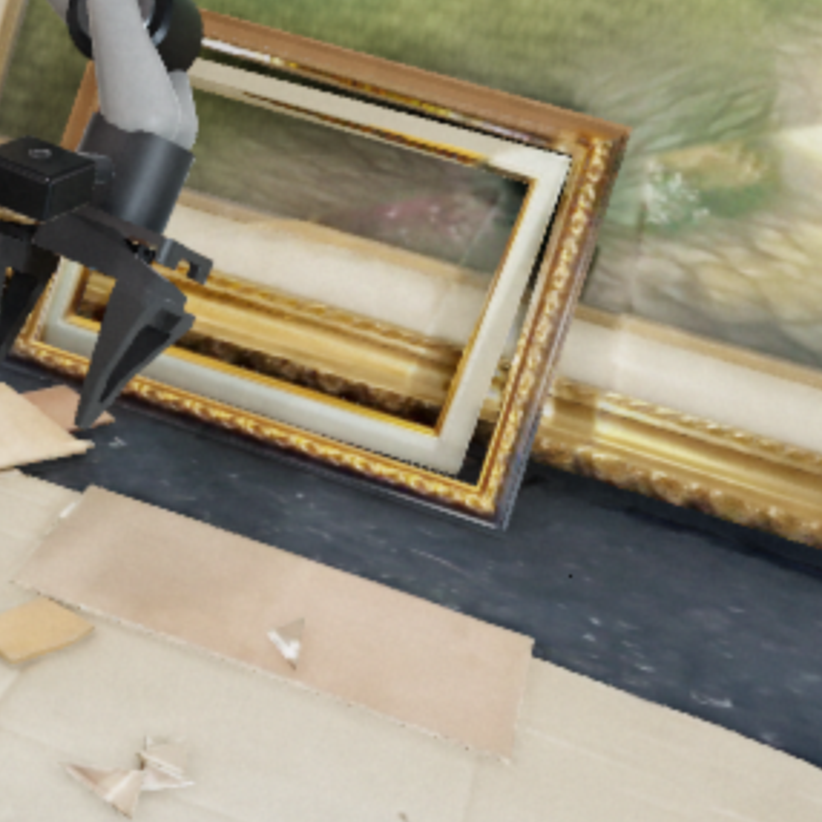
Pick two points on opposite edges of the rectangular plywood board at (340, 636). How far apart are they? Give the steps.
True size: about 28.3 cm
Opposite edges: (52, 531), (522, 702)
Size in pixels = sqrt((522 - 52)^2 + (702 - 531)^2) = 500 px
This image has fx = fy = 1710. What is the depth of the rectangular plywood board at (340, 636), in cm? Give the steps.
Depth = focal length * true size / size in pixels = 1710 * 28.3 / 500 = 96.8 cm
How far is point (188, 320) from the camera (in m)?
0.859
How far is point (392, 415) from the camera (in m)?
1.175
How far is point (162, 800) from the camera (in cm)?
79.9
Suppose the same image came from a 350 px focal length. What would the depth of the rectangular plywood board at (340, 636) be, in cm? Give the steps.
Depth = focal length * true size / size in pixels = 350 * 28.3 / 500 = 19.8 cm
